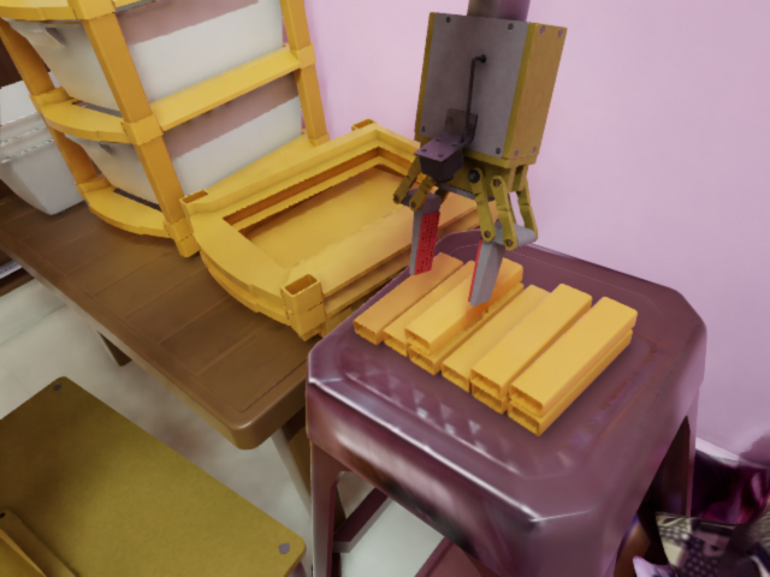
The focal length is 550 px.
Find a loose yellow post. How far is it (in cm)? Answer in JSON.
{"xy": [602, 332], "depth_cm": 46.3}
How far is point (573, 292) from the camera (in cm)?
50.5
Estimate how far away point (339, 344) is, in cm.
54.7
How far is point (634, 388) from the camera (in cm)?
46.6
